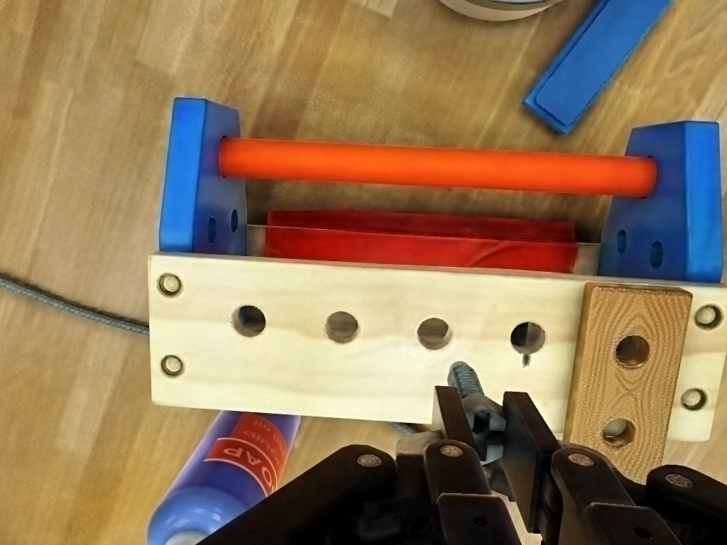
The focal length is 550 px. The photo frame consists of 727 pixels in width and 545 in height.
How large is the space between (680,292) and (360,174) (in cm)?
15.1

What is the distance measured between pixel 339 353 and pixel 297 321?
0.075ft

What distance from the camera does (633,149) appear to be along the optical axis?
0.29 metres

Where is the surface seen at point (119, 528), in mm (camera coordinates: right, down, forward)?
(-180, 189, 405)

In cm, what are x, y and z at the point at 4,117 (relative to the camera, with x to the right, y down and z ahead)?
(-22.6, -9.8, 34.7)

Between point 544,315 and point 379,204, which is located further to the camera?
point 379,204

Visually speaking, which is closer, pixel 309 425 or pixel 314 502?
pixel 314 502

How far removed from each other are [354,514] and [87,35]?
0.34 meters

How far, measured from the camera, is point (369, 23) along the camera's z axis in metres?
0.33

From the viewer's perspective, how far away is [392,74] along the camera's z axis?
1.083 feet

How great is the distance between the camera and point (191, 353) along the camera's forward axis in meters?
0.24

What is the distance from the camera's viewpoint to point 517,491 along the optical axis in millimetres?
143

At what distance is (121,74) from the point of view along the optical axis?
338 mm

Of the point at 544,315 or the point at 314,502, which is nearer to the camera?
the point at 314,502

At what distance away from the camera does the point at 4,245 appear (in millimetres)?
364

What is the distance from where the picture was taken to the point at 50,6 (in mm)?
331

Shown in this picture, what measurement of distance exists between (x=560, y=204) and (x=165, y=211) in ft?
0.76
